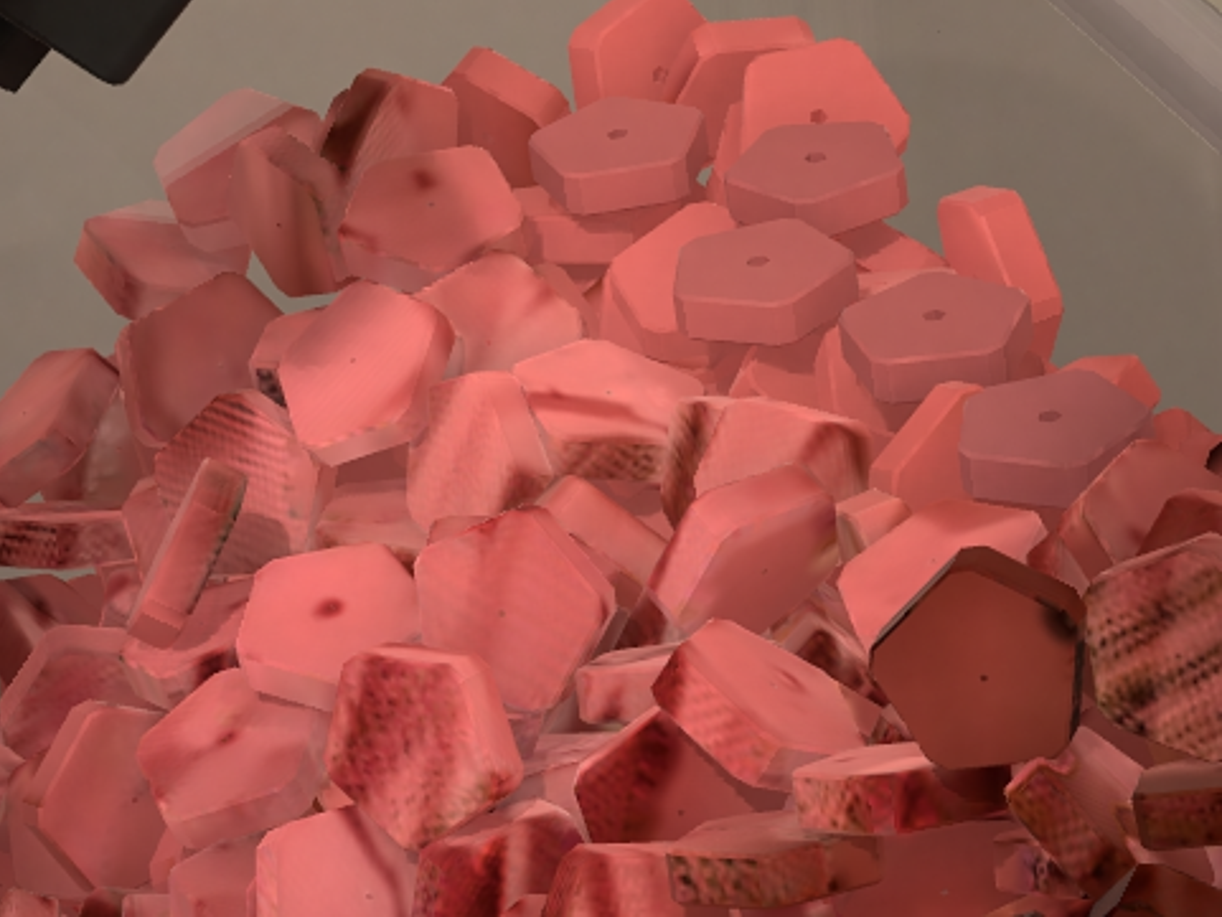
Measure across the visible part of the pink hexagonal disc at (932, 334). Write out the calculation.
Actual size ≈ 1.6 cm
Opposite edges: (843, 354), (1030, 313)
Apparent size = √((1030 - 843)² + (354 - 313)²) = 191 px
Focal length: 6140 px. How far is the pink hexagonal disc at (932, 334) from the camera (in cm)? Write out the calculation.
Depth = focal length · actual size / apparent size = 6140 · 1.6 / 191 = 51.4 cm
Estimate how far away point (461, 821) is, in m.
0.472
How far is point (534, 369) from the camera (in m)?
0.529
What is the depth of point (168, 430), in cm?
54.9
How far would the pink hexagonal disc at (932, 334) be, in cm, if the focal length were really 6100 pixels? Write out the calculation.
Depth = focal length · actual size / apparent size = 6100 · 1.6 / 191 = 51.1 cm
